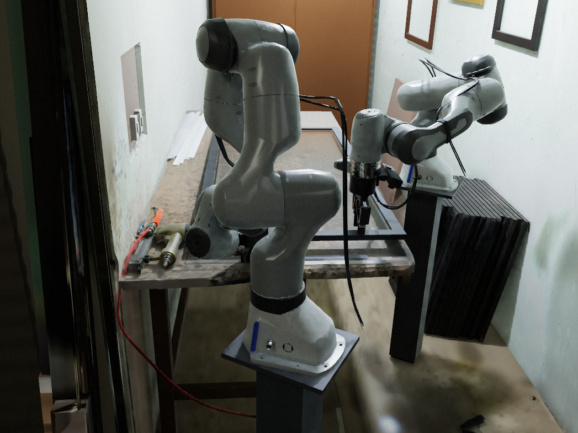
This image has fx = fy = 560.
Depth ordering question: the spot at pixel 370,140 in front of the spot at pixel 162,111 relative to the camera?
yes

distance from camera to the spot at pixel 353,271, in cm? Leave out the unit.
154

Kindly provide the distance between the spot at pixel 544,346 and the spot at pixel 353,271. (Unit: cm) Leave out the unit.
114

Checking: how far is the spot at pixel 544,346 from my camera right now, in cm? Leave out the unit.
222

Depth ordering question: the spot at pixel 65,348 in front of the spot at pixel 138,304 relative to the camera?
yes

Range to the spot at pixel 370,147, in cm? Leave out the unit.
148

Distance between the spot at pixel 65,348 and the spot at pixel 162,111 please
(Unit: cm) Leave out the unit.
114

